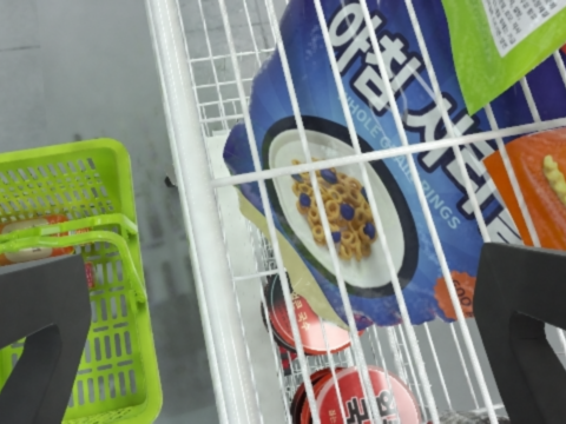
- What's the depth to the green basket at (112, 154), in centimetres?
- About 67.5cm.
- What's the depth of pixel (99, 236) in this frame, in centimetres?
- About 48.5cm.
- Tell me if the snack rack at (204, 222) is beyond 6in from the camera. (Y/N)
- Y.
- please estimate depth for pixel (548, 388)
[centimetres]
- About 8.0cm.
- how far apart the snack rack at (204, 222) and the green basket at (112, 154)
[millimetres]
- About 489mm.
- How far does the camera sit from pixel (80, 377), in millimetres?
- About 729mm.
